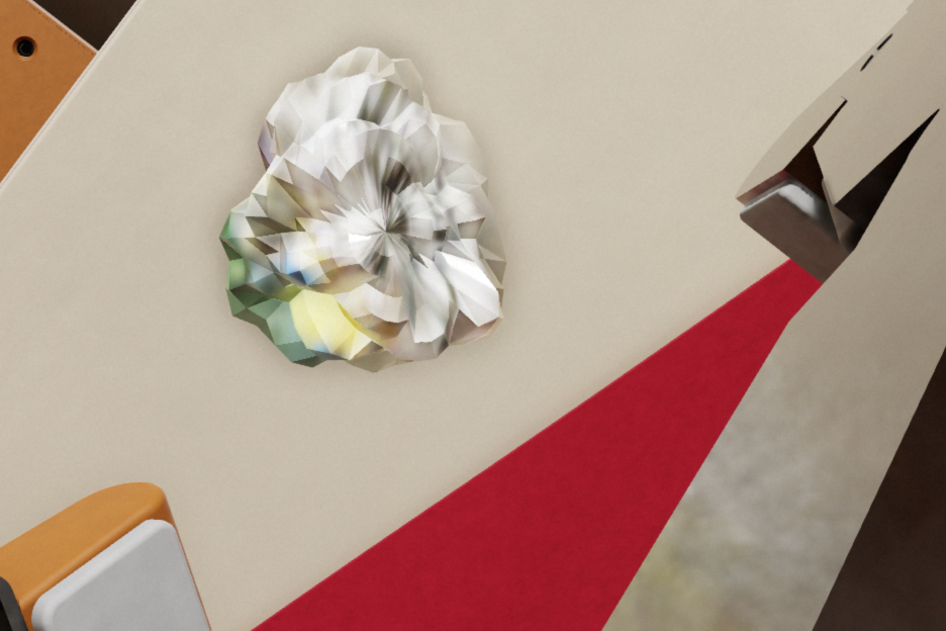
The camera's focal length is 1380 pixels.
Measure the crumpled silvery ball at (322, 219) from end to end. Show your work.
Physical size ≈ 5.1 cm
Endpoints: (221, 242), (487, 182)
Size in the image = sqrt((487 - 221)^2 + (242 - 182)^2) = 273 px
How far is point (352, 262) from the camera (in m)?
0.229
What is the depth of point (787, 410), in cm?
7.0
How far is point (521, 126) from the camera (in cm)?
26.1
